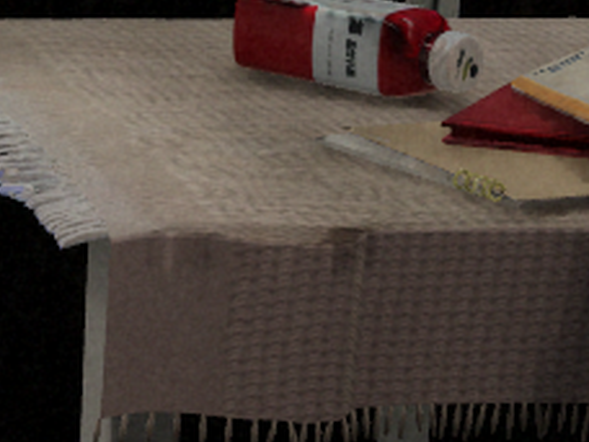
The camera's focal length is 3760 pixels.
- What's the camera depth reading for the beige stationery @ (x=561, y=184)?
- The depth is 2.27 m.
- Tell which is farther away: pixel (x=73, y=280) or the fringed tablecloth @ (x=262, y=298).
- That would be pixel (x=73, y=280).
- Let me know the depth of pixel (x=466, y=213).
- It's about 2.22 m away.
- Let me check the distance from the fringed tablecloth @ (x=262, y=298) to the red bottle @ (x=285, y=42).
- Estimated: 0.47 m.
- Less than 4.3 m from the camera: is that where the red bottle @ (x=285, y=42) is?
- yes
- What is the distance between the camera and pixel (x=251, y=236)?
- 2.15 m or so.
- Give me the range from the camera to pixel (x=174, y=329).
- Looks like 2.16 m.
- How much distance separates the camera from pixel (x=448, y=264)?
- It's 2.20 m away.
